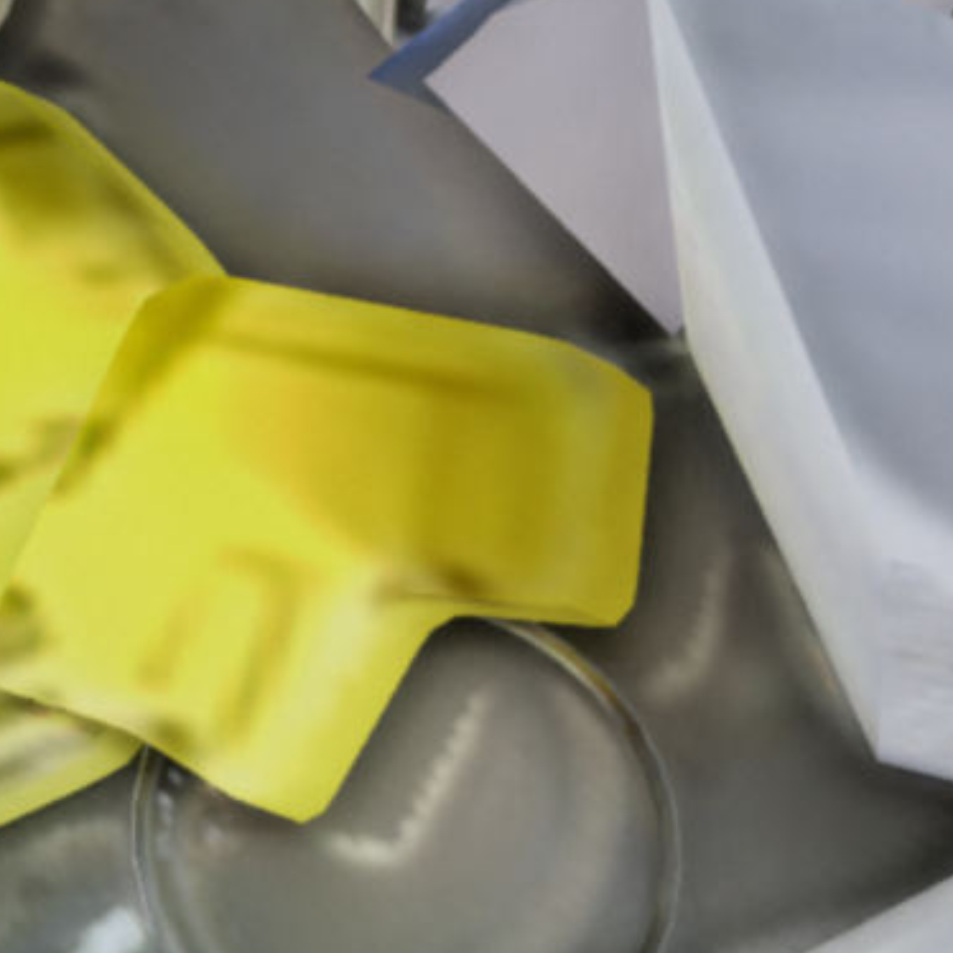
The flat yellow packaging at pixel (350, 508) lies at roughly 21.8 centimetres from the camera.
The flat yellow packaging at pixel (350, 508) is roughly 5.8 centimetres across.
